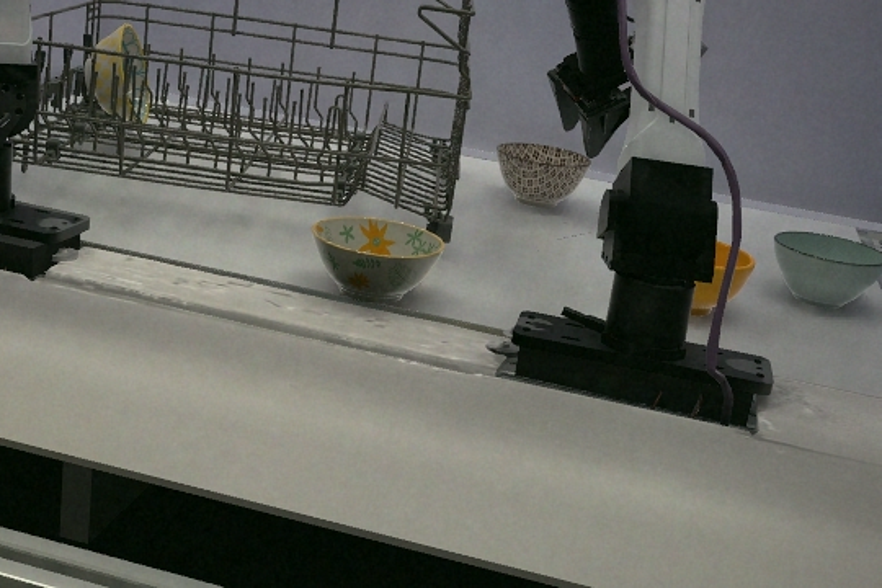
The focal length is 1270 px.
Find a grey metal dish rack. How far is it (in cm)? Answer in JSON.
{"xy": [440, 152], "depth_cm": 158.5}
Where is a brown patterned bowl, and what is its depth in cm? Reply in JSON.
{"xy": [521, 165], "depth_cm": 152.1}
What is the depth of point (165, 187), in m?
1.43
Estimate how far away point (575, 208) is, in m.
1.58
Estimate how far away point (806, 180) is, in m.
1.71
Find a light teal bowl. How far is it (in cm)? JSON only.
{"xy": [819, 271], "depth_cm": 126.8}
